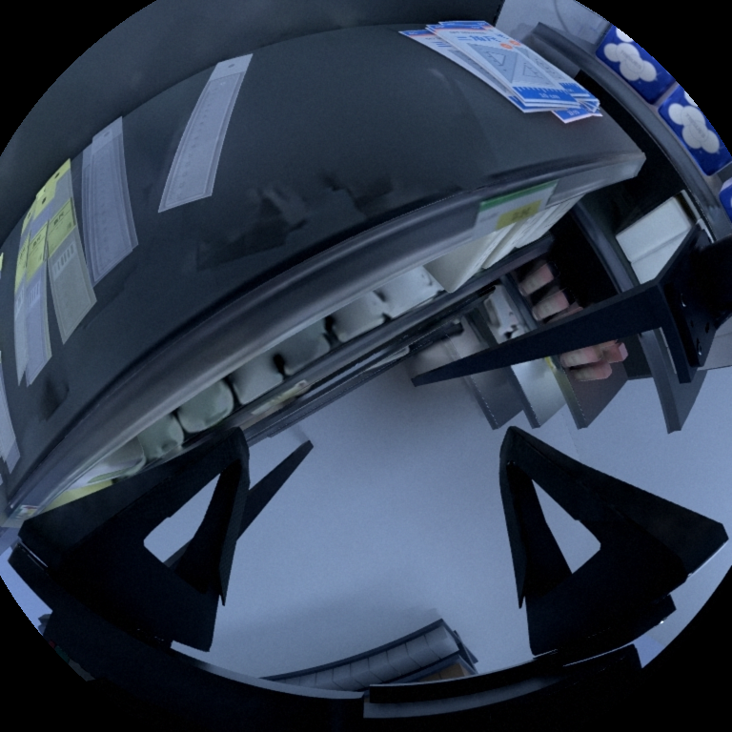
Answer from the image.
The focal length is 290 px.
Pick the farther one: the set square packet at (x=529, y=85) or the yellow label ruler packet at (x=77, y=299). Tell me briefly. The set square packet lies farther out.
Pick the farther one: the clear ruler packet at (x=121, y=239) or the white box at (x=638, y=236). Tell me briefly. The white box lies farther out.
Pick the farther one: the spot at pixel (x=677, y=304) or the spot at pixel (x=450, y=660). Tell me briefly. The spot at pixel (x=450, y=660) lies farther out.
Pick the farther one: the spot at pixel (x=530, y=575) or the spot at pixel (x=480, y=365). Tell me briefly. The spot at pixel (x=480, y=365) lies farther out.
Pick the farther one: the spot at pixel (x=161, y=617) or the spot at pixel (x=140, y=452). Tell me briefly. The spot at pixel (x=140, y=452) lies farther out.
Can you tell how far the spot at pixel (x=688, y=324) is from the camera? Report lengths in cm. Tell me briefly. That's 11 centimeters.
